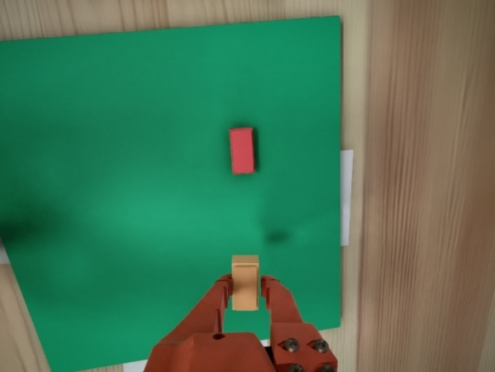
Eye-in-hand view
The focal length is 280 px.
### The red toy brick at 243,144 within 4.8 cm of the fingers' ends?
no

